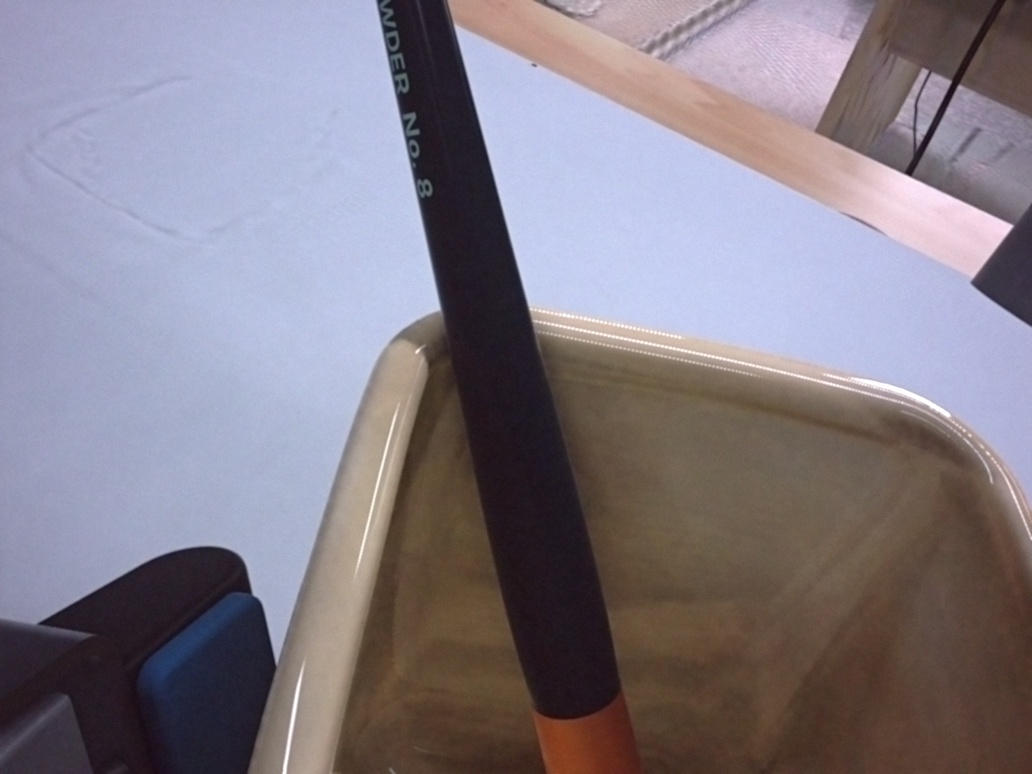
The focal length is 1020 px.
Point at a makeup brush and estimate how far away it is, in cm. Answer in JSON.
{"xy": [468, 205], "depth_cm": 11.0}
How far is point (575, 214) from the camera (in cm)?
36.0
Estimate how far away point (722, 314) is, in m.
0.336
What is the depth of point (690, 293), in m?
0.341
